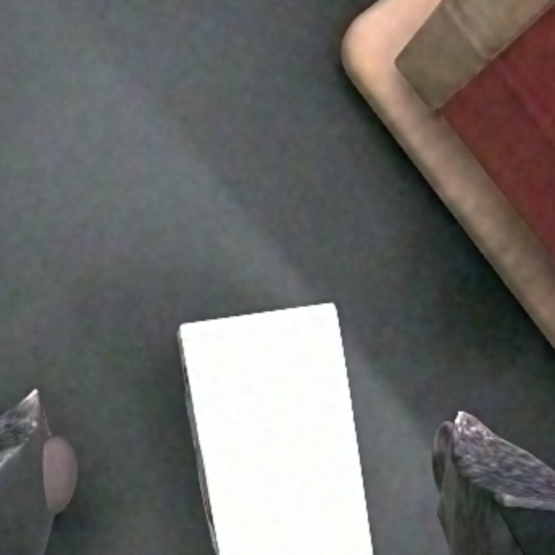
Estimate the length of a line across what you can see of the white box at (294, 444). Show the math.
True size ≈ 2.3 cm
Edge pixels: (196, 460), (356, 435)
Size in the image = sqrt((356 - 196)^2 + (460 - 435)^2) = 162 px
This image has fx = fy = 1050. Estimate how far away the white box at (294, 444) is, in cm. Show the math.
Distance = focal length * true size / size in the image = 1050 * 2.3 / 162 = 14.9 cm
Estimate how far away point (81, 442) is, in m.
0.171
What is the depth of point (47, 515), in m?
0.138
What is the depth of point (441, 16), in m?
0.139
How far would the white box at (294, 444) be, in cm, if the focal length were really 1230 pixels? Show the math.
Distance = focal length * true size / size in the image = 1230 * 2.3 / 162 = 17.5 cm
